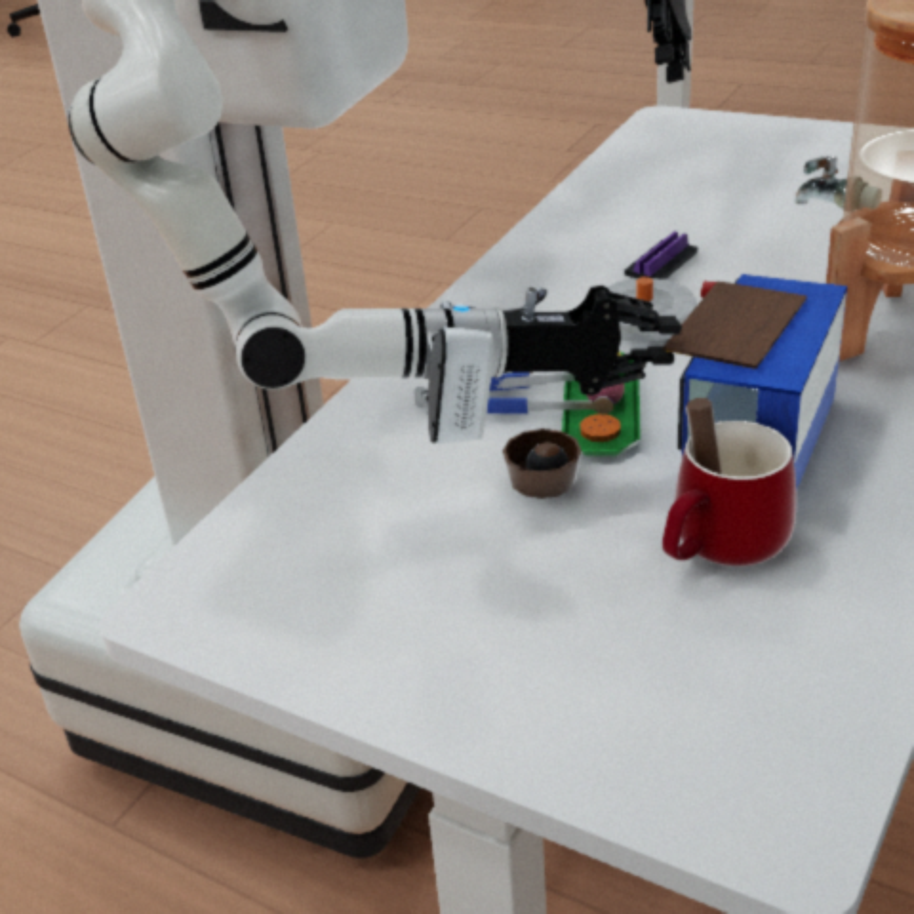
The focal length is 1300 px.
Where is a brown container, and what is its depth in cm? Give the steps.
Position in the image: (551, 480)
Endpoints: (506, 463), (578, 463)
Size in pixels = 578 - 506 = 72 px
Physical size ≈ 6.1 cm
Depth = focal length × physical size / size in pixels = 1300 × 6.1 / 72 = 110.1 cm
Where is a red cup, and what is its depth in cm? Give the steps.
Position in the image: (758, 484)
Endpoints: (725, 565), (739, 421)
Size in pixels = √((739 - 725)² + (565 - 421)²) = 145 px
Physical size ≈ 11.6 cm
Depth = focal length × physical size / size in pixels = 1300 × 11.6 / 145 = 104.0 cm
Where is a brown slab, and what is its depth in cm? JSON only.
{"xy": [722, 322], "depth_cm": 109.5}
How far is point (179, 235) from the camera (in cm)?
98.0
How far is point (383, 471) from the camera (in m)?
1.191
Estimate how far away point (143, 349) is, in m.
1.546
